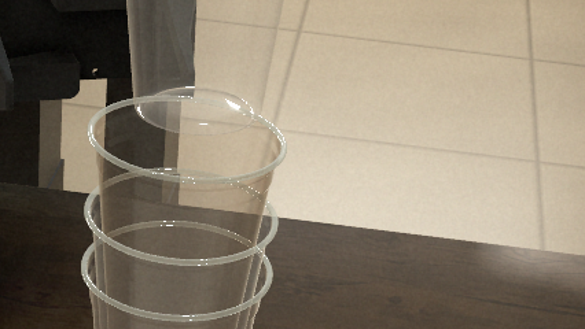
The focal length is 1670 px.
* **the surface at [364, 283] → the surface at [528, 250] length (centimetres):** 11.1
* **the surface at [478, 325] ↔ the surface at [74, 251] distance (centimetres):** 22.6
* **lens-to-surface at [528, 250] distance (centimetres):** 97.3
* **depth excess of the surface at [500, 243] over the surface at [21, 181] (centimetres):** 126.8
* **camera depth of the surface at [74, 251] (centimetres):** 92.8
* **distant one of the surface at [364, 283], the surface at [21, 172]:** surface at [21, 172]
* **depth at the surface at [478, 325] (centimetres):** 89.4
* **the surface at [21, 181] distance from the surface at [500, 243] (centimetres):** 137.6
